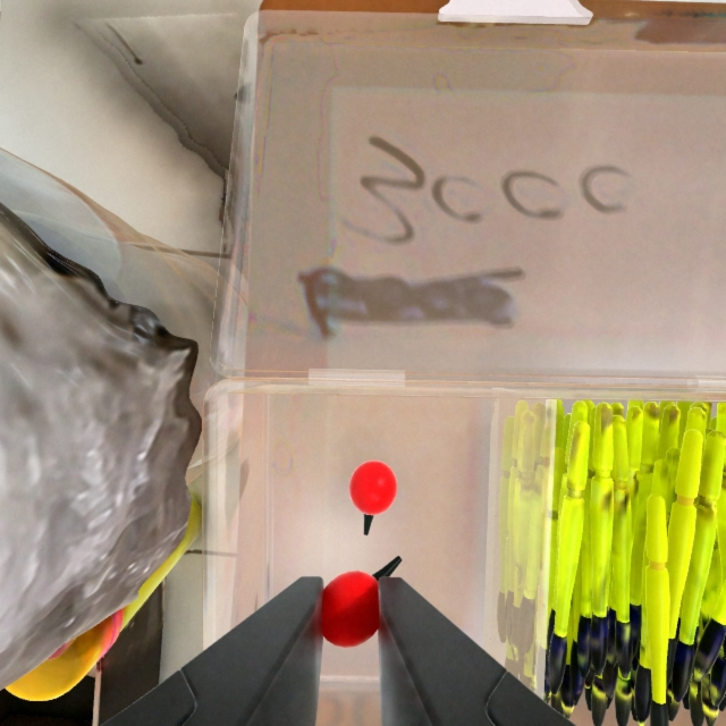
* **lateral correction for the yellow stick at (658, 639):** Right.
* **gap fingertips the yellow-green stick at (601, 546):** 54 millimeters.
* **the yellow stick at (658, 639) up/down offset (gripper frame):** 15 millimeters down.
